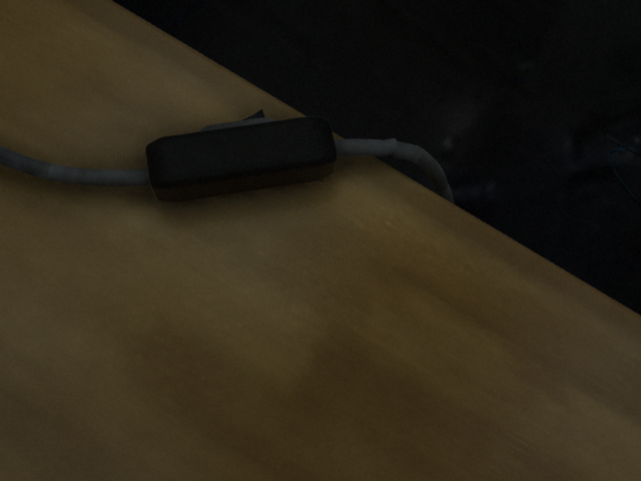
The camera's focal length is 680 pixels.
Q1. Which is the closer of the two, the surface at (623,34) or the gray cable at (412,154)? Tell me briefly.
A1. The gray cable at (412,154) is in front.

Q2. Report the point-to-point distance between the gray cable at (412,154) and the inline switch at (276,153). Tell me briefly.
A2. Roughly 53 mm in a straight line.

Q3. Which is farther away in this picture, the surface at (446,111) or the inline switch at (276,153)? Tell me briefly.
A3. It's the surface at (446,111).

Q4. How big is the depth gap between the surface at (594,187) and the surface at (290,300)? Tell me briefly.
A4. It's 844 mm deeper.

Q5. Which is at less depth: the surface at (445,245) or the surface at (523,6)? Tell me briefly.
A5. Pretty sure it's the surface at (445,245).

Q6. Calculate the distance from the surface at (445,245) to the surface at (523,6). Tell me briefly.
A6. Around 1046 mm.

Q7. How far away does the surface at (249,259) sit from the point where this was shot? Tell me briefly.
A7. Estimated at 240 mm.

